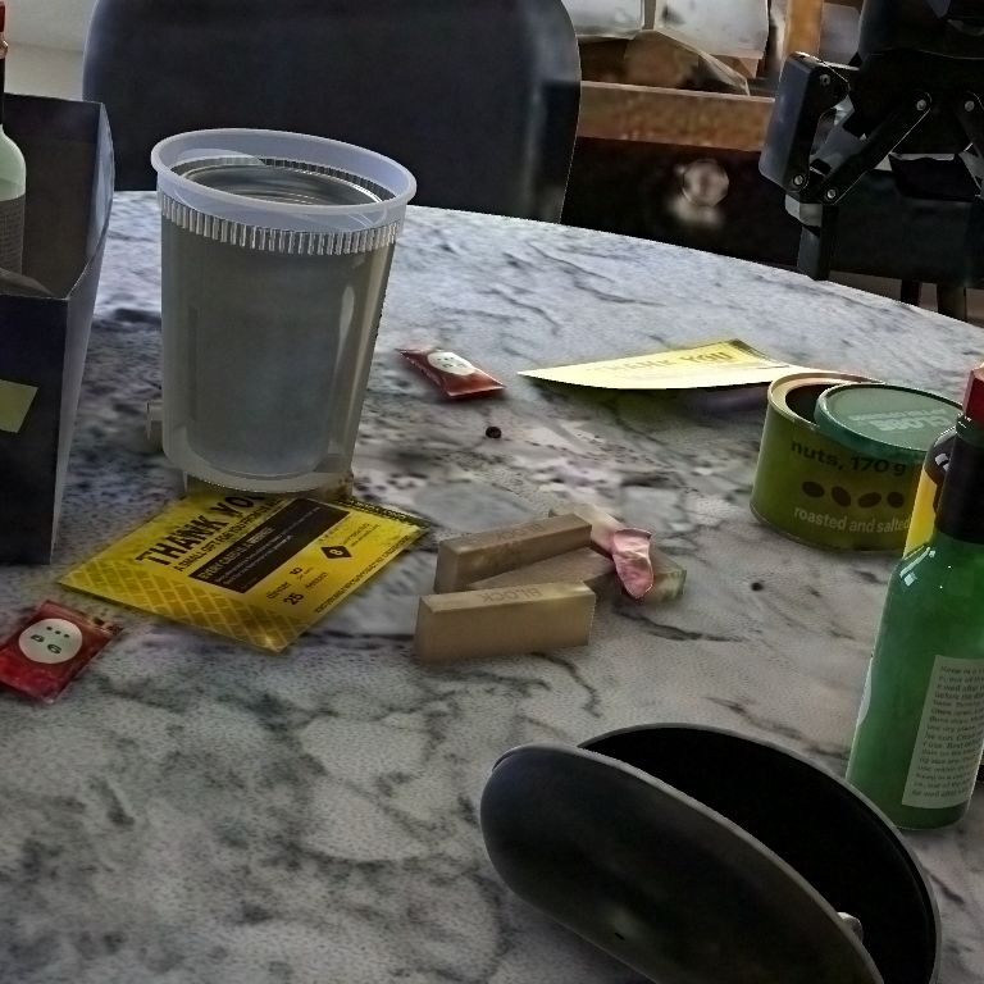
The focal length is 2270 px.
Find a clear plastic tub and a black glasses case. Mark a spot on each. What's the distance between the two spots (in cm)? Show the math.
Clear plastic tub: at (231, 417), depth ≈ 99.5 cm
Black glasses case: at (639, 873), depth ≈ 69.6 cm
Gap in the image plane ≈ 23.5 cm
Depth gap = 99.5 - 69.6 = 29.9 cm
Total distance = √(gap in the image plane² + depth gap²) = √(23.5² + 29.9²) = 38.0 cm
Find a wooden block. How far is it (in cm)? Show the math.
Pixel: (452, 631)
Edges: (415, 631), (593, 613)
Size in the image = √((593 - 415)² + (631 - 613)²) = 179 px
Physical size ≈ 7.7 cm
Distance from the camera = focal length · physical size / size in the image = 2270 · 7.7 / 179 = 97.6 cm
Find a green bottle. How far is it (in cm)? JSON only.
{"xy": [966, 642], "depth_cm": 82.9}
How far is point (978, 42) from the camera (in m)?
1.018
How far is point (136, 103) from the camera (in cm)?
208.6
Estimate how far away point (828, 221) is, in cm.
105.6
